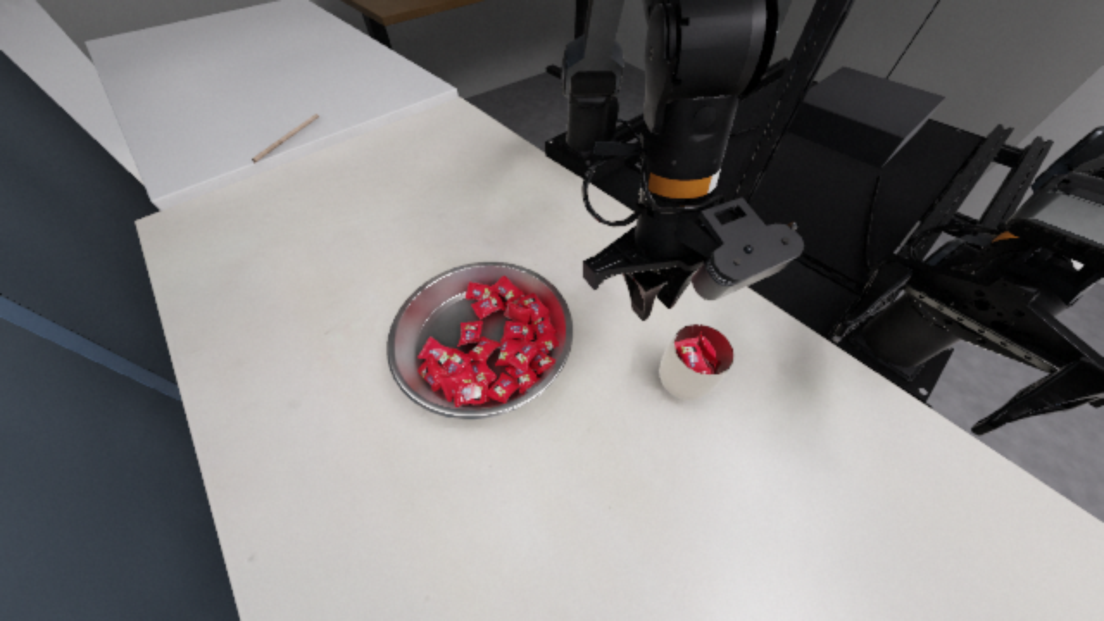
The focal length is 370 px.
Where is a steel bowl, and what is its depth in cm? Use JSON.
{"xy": [435, 319], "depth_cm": 51.8}
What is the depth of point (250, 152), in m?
0.74
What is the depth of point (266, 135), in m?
0.78
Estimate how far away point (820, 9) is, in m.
0.41
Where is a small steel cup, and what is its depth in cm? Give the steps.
Position in the image: (683, 376)
Opposite edges: (675, 396), (715, 329)
Size in the image = √((715 - 675)² + (396 - 329)²) = 78 px
True size ≈ 9.1 cm
Depth = focal length × true size / size in the image = 370 × 9.1 / 78 = 43.2 cm
